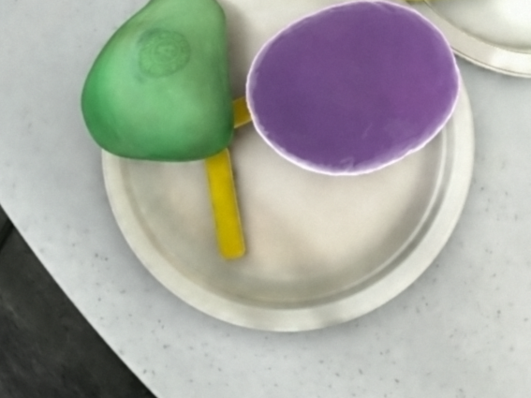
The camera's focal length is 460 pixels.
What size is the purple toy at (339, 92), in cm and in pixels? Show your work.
Physical size: about 8.4 cm
Edge pixels: (254, 126), (451, 49)
Size in the image = sqrt((451 - 254)^2 + (126 - 49)^2) = 212 px
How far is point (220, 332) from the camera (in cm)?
22.2
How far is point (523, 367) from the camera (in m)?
0.228
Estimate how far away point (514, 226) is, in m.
0.228
